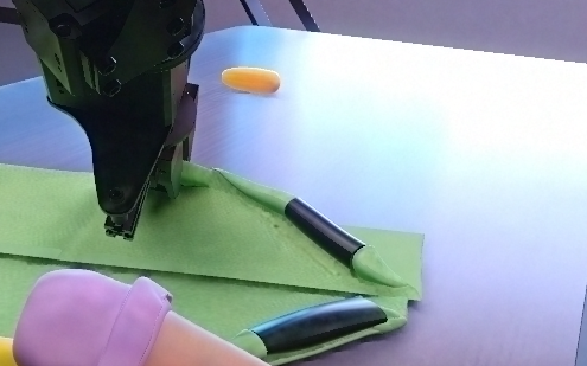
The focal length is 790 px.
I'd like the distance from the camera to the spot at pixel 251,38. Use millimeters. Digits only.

863

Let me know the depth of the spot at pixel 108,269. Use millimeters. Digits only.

316

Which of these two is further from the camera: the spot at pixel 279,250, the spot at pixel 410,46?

spot at pixel 410,46

